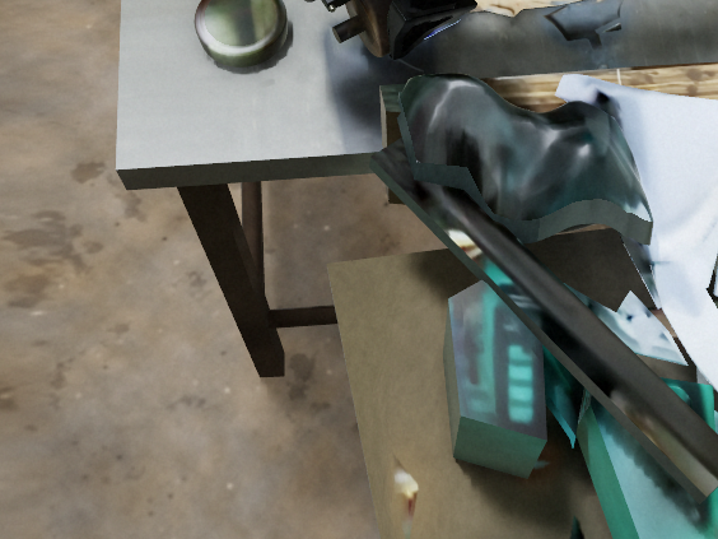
The small upright box at 498,344 is at a depth of 72.1 cm.
The point at 419,103 is at a depth of 76.5 cm.
The white strip at 713,344 is at a depth of 76.4 cm.
